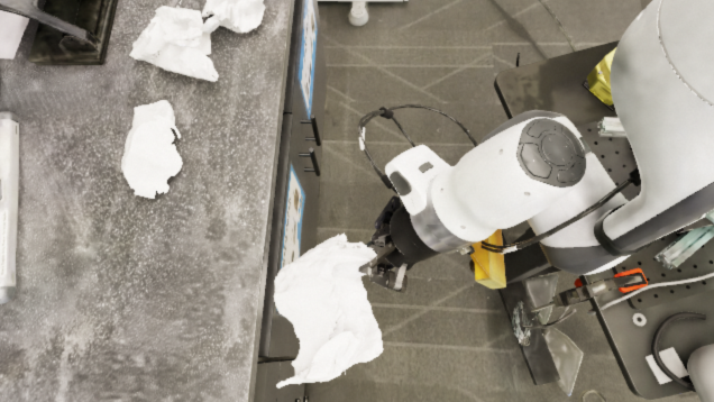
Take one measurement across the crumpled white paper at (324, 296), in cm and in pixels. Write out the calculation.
Actual span ≈ 19.4 cm
Opposite edges: (321, 242), (330, 379)
Span in the image = √((330 − 321)² + (379 − 242)²) = 137 px
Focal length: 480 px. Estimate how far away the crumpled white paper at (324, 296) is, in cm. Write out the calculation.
Distance from the camera = focal length × actual span / span in the image = 480 × 19.4 / 137 = 68.0 cm
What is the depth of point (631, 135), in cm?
35.0
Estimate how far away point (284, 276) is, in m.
0.74
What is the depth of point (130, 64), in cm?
81.5
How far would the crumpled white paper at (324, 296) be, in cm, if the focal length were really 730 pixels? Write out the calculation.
Distance from the camera = focal length × actual span / span in the image = 730 × 19.4 / 137 = 103.4 cm
